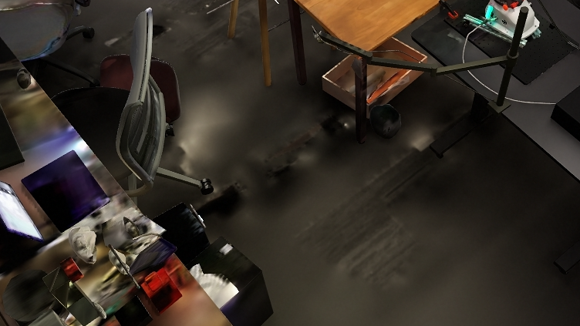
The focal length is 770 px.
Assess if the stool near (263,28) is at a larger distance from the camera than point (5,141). yes
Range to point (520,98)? 298 cm, roughly.
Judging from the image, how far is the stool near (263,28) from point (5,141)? My estimate is 136 cm.
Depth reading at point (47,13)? It's 381 cm away.
